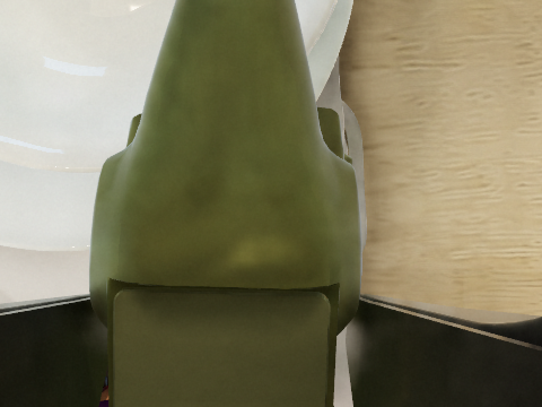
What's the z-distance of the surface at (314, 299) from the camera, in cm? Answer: 9.6 cm
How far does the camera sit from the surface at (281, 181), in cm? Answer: 9.5 cm
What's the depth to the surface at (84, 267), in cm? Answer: 22.6 cm
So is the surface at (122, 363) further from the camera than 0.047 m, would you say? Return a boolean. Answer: true
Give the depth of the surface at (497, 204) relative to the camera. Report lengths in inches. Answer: 8.8 in
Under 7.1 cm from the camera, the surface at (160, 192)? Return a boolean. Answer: false
